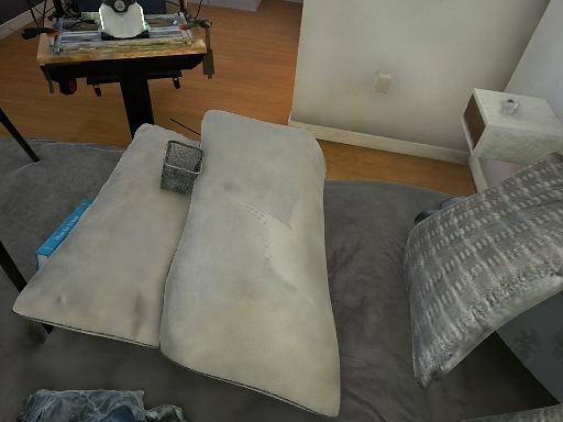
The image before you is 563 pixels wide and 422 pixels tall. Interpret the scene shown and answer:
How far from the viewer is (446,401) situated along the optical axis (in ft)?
3.031

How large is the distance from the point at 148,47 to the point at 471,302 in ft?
4.578

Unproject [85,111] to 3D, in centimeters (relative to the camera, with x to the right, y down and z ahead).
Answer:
(-124.0, -62.8, 254.1)

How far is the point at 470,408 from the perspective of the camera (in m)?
0.917

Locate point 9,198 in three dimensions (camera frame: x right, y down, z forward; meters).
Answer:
(-0.857, -0.040, 1.266)

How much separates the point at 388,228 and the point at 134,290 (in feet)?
2.605

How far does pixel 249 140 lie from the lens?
1.093 meters

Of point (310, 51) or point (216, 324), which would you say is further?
point (310, 51)

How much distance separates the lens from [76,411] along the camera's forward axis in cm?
78.4

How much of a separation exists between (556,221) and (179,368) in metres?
0.839

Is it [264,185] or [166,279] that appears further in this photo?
[264,185]

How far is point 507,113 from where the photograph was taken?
160.8 centimetres

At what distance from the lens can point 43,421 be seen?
2.484 feet

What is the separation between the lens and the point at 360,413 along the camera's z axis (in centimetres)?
86.3

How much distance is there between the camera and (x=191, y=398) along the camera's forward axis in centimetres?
88.0

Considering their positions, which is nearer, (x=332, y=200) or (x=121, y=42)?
(x=332, y=200)

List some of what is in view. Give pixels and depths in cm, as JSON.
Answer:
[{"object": "large patterned cushion", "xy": [518, 226], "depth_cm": 81.3}, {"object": "light gray pillow", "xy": [227, 281], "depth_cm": 83.4}, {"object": "gray pen holder", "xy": [174, 186], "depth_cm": 109.8}]

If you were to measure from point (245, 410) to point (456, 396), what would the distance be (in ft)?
1.604
